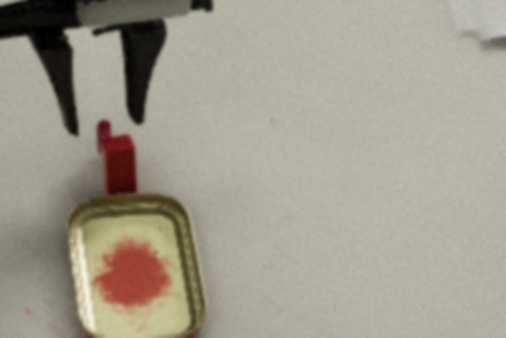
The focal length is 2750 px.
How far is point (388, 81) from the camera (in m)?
2.019
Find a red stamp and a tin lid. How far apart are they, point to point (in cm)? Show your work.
Red stamp: at (125, 159), depth ≈ 189.3 cm
Tin lid: at (145, 258), depth ≈ 186.8 cm
Difference in the image plane ≈ 6.7 cm
Depth difference = 189.3 - 186.8 = 2.5 cm
Total distance = √(difference in the image plane² + depth difference²) = √(6.7² + 2.5²) = 7.2 cm
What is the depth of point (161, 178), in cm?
193.1
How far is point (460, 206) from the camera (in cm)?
192.5
